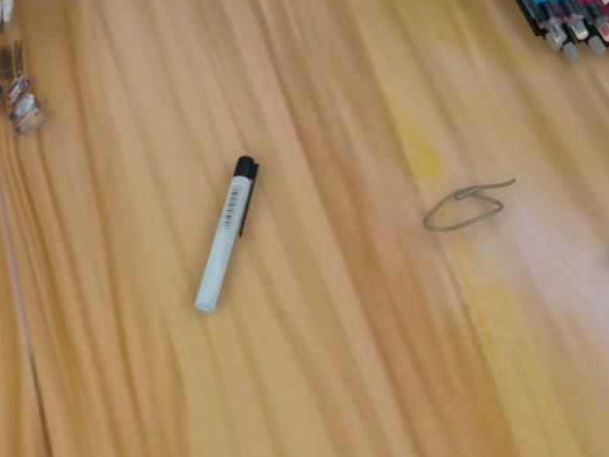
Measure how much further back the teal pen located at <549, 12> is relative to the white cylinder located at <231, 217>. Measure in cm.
Approximately 6.9 cm.
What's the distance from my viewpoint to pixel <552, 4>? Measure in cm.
Approximately 46.3 cm.
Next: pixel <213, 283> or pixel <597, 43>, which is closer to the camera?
Pixel <213, 283>.
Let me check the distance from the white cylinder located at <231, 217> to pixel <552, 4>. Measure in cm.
Approximately 22.0 cm.
